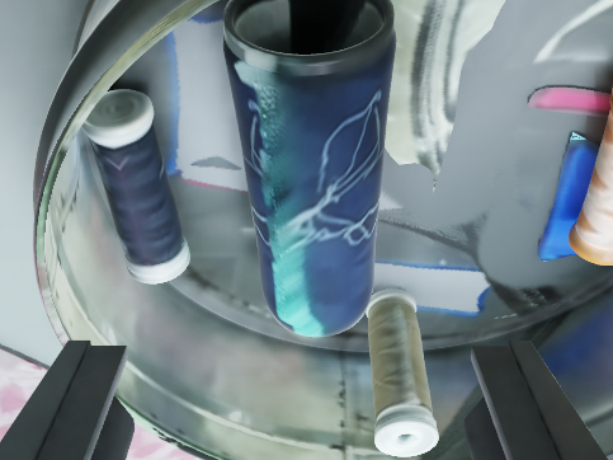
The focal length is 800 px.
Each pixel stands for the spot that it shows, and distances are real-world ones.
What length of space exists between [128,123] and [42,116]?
0.125 feet

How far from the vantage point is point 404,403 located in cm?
24.1

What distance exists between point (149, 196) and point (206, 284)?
0.06m

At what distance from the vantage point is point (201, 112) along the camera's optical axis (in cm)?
22.4

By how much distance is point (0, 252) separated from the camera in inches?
10.47

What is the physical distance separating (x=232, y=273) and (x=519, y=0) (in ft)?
0.42

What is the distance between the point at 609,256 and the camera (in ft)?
0.78

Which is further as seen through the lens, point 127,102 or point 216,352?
point 216,352

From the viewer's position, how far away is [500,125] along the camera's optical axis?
229 millimetres

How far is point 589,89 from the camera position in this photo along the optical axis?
22.1 cm

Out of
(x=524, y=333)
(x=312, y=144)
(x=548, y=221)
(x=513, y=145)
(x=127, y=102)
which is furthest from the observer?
(x=524, y=333)

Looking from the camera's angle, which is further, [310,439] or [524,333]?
[524,333]

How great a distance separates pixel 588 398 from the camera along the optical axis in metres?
0.26

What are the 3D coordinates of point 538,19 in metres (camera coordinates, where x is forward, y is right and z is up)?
(0.206, 0.060, 0.054)

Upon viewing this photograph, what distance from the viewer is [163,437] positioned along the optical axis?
0.23 meters

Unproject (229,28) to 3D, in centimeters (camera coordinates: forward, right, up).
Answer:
(17.8, -1.7, 4.5)

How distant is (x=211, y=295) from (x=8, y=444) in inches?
5.74
